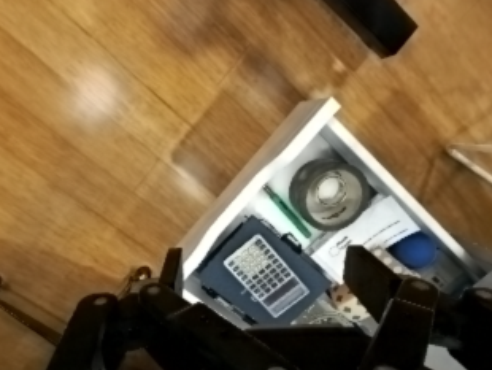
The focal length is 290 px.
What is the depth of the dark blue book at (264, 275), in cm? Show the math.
Actual size ~ 12.9 cm
Endpoints: (236, 307), (290, 247)
Size in the image = sqrt((290 - 236)**2 + (307 - 247)**2) = 81 px
Depth = focal length * actual size / size in the image = 290 * 12.9 / 81 = 46.2 cm
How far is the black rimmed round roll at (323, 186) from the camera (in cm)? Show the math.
Actual size ~ 10.8 cm
Endpoints: (302, 165), (356, 219)
Size in the image = sqrt((356 - 302)**2 + (219 - 165)**2) = 76 px
Depth = focal length * actual size / size in the image = 290 * 10.8 / 76 = 41.2 cm
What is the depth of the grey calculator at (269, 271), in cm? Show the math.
Actual size ~ 6.9 cm
Endpoints: (249, 290), (283, 260)
Size in the image = sqrt((283 - 249)**2 + (290 - 260)**2) = 45 px
Depth = focal length * actual size / size in the image = 290 * 6.9 / 45 = 44.5 cm
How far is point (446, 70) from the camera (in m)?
0.867
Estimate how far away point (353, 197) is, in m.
0.428
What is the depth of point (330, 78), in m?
0.862
